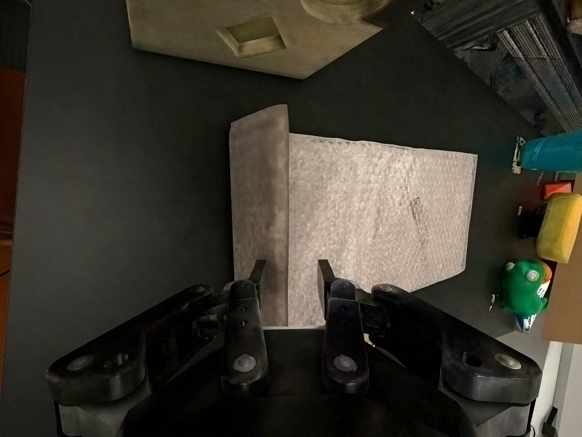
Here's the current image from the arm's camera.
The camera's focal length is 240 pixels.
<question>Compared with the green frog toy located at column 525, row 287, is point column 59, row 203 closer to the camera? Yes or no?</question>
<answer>yes</answer>
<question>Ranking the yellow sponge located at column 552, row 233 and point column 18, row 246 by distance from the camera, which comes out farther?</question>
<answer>That would be the yellow sponge located at column 552, row 233.</answer>
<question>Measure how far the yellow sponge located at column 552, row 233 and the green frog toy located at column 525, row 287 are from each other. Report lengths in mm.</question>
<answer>125 mm</answer>
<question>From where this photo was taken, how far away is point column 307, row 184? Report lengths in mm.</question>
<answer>Maybe 246 mm.</answer>
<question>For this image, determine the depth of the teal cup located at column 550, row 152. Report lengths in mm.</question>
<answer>Estimated at 470 mm.</answer>
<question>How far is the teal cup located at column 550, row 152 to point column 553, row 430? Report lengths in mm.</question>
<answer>Somewhere around 1090 mm.</answer>
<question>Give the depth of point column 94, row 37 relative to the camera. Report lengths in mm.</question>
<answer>154 mm.</answer>
